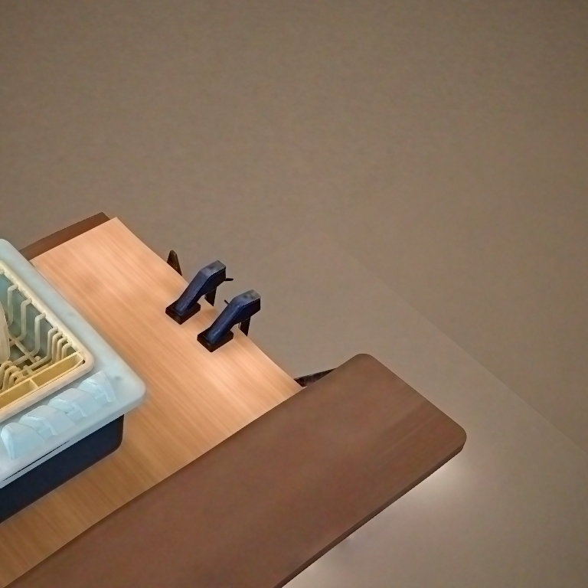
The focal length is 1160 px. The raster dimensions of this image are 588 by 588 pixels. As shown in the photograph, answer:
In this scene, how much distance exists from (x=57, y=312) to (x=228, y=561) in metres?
0.331

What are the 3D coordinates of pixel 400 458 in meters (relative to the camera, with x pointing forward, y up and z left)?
(1.092, -0.155, -0.101)

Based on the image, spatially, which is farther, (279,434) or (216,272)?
(216,272)

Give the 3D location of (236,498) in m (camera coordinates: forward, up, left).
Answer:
(1.040, -0.184, 0.052)

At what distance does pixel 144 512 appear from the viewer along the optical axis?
101.9cm

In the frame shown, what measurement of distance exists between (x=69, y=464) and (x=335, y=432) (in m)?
0.256

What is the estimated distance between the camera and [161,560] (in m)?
0.990

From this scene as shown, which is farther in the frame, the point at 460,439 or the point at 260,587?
the point at 460,439

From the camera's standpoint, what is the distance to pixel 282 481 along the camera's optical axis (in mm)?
1059

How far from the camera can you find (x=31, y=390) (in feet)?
3.671

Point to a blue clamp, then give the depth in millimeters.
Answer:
(237, 305), 1268 millimeters

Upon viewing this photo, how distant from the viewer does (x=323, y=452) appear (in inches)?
42.76

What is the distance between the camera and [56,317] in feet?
3.807

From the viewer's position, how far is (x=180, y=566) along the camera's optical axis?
98.8 centimetres

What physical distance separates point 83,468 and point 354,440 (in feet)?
0.877

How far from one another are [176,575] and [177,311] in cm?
37.9

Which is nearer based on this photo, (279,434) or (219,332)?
(279,434)

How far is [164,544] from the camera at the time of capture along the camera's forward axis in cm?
100.0

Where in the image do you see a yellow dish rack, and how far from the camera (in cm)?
[27, 397], 109.1 cm
